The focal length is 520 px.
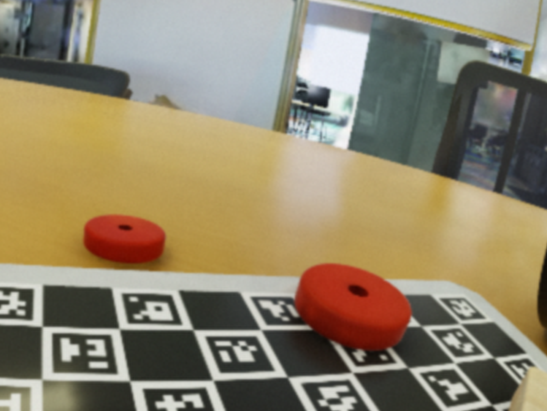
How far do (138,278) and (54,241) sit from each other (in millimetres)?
86

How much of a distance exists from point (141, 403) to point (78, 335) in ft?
0.089

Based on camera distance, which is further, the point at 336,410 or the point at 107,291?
the point at 107,291

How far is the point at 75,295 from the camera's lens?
133 millimetres

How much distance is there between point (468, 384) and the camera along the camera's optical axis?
142 mm

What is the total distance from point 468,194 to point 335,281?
48.8 cm

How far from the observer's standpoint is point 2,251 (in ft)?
0.635

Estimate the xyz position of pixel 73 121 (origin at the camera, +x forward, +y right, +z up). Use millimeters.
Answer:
(519, -211, 92)

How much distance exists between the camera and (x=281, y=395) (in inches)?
4.66

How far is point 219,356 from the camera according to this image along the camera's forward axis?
0.415ft

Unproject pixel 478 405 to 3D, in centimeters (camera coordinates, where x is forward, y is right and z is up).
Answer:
(13.3, 6.0, -5.5)

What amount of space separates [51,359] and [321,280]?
84 millimetres

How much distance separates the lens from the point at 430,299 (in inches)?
7.48

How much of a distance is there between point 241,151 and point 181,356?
414mm

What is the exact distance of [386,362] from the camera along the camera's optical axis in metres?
0.143

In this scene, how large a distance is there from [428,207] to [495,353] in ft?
1.027

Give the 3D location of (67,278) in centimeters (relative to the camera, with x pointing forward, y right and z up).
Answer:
(14.0, -5.9, -2.1)

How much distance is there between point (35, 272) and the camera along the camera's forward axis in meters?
0.138

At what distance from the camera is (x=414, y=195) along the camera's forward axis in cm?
50.1
